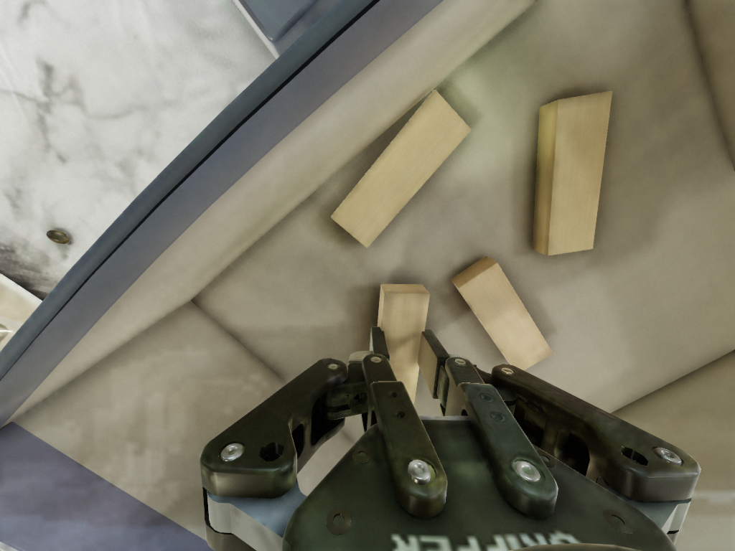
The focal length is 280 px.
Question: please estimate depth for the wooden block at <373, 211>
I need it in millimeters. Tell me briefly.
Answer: The wooden block at <373, 211> lies at roughly 143 mm from the camera.

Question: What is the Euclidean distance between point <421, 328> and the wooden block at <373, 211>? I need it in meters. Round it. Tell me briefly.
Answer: Between point <421, 328> and the wooden block at <373, 211>, the distance is 0.07 m.

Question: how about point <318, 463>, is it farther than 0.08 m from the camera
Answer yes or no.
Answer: Yes

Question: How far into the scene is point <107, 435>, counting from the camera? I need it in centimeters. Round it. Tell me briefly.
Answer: The z-distance from the camera to point <107, 435> is 10 cm.

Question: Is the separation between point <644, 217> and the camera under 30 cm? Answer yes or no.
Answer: Yes

